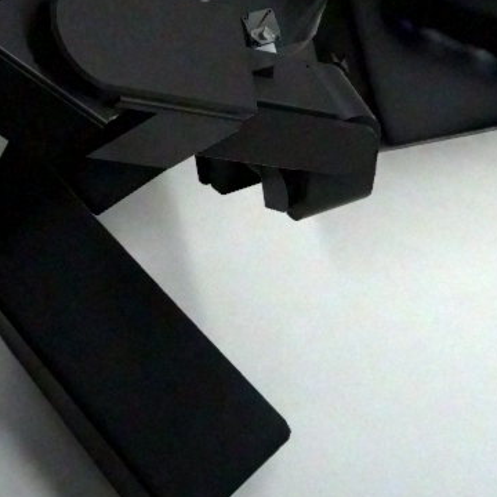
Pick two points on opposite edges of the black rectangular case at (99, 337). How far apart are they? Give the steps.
Physical size ≈ 13.0 cm
Edge pixels: (41, 392), (157, 284)
Size in pixels = √((157 - 41)² + (392 - 284)²) = 158 px
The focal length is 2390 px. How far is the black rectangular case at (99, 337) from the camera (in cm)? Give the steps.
Distance from the camera = focal length × physical size / size in pixels = 2390 × 13.0 / 158 = 196.6 cm
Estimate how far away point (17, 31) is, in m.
1.475
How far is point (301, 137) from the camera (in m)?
1.667
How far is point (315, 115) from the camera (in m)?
1.669
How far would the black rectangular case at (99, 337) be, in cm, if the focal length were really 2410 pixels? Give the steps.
Distance from the camera = focal length × physical size / size in pixels = 2410 × 13.0 / 158 = 198.3 cm
